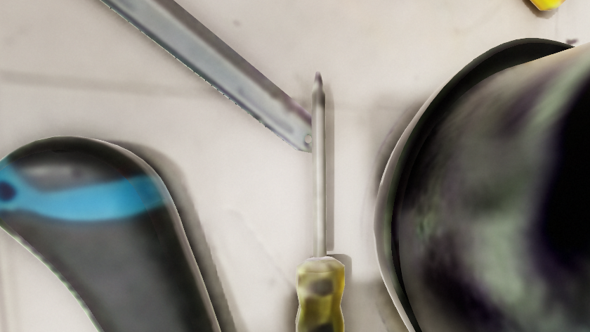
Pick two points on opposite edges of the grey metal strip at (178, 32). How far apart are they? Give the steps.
Real size ≈ 1.5 cm
Opposite edges: (165, 50), (192, 15)
Apparent size = √((192 - 165)² + (50 - 15)²) = 44 px
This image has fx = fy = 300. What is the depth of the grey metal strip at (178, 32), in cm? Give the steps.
Distance from the camera = focal length × real size / apparent size = 300 × 1.5 / 44 = 10.2 cm
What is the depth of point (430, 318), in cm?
10.5
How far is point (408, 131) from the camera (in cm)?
11.8
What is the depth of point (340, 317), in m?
0.120
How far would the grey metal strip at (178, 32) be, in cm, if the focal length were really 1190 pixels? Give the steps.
Distance from the camera = focal length × real size / apparent size = 1190 × 1.5 / 44 = 40.6 cm
